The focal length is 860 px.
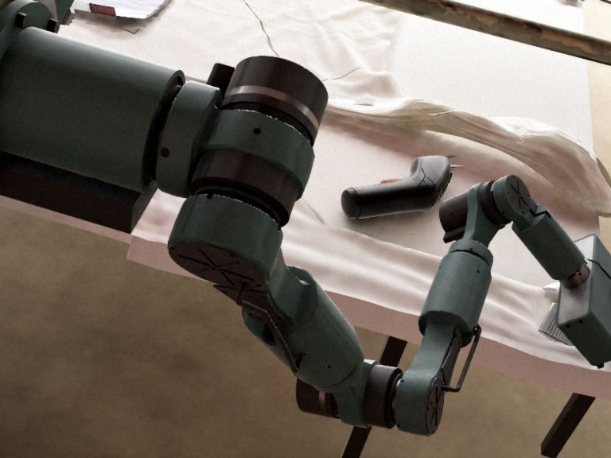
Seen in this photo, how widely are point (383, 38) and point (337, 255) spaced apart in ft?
1.984

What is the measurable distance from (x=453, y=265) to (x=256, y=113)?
1.304 ft

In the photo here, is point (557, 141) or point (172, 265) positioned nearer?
point (172, 265)

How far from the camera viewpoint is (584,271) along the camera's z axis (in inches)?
40.06

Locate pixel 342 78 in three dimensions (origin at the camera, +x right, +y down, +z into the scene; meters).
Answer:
(0.063, -0.256, 1.458)

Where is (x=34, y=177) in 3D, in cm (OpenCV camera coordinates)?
(-19.9, -3.8, 62.9)

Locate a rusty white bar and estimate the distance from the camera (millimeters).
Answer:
(540, 33), 945 millimeters

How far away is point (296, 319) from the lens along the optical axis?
66.0 centimetres

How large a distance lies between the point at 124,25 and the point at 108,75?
91.6 centimetres

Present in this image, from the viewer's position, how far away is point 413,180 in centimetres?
123.1

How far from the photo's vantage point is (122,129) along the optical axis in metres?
0.579

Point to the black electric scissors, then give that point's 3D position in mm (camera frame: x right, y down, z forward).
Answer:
[390, 199], at (118, -40, 1200)

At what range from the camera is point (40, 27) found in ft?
2.073

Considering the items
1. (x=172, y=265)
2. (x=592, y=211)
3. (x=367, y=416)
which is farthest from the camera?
(x=592, y=211)

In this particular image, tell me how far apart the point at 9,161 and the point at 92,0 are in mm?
915

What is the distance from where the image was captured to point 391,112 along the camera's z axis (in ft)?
4.523

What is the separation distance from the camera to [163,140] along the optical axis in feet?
1.914

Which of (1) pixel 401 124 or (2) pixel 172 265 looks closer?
(2) pixel 172 265

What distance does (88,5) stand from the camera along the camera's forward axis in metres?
1.260
